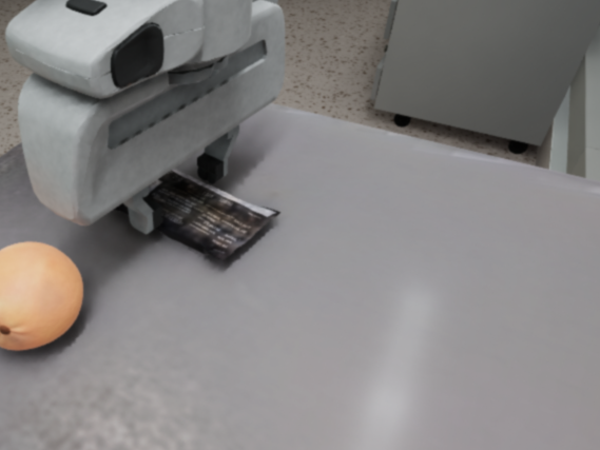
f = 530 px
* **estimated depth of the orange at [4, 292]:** 25 cm
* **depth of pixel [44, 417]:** 25 cm
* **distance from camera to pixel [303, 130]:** 49 cm
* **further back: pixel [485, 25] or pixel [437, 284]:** pixel [485, 25]
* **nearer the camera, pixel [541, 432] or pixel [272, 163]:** pixel [541, 432]
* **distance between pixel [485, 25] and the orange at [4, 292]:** 189 cm
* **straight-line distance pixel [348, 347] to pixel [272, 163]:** 19 cm
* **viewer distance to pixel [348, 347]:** 31 cm
